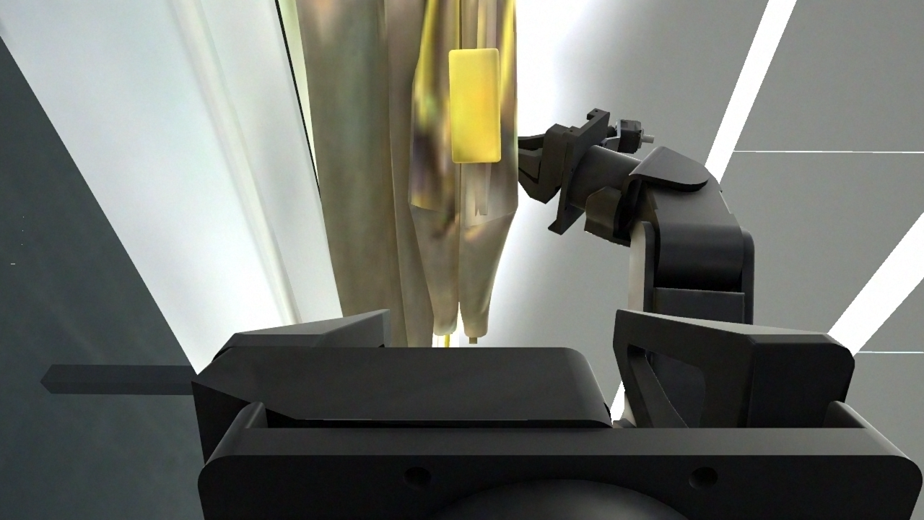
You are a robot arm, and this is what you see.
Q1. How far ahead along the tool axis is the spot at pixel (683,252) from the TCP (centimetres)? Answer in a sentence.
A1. The gripper's remaining advance to be level with the spot at pixel (683,252) is 19 cm.

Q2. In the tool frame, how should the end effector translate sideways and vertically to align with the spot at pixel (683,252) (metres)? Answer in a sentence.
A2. Aligning the claw with the spot at pixel (683,252) in the gripper frame takes 0.14 m to the right and 0.04 m down.

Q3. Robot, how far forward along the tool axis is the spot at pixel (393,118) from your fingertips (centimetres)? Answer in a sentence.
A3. Along the gripper's pointing direction, the spot at pixel (393,118) lies ahead of the fingertips by 20 cm.

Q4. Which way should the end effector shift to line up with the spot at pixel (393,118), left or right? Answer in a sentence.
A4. Relative to the end effector, the spot at pixel (393,118) falls on the left.

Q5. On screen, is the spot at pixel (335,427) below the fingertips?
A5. Yep.

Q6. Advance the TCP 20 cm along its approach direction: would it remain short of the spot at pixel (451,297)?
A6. Yep

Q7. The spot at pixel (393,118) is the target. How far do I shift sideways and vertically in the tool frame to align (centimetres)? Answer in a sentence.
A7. To center the spot at pixel (393,118) on the tool axis, the gripper moves 6 cm to the left and 5 cm up.

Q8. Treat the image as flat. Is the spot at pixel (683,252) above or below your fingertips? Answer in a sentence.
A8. The spot at pixel (683,252) appears above the fingertips in the image.

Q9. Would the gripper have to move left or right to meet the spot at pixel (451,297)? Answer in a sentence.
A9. With the gripper as reference, the spot at pixel (451,297) sits to the left.

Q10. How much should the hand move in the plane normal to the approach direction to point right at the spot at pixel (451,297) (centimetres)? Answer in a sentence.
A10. To line the gripper up with the spot at pixel (451,297) in its own frame, it should move 2 cm to the left and 13 cm down.

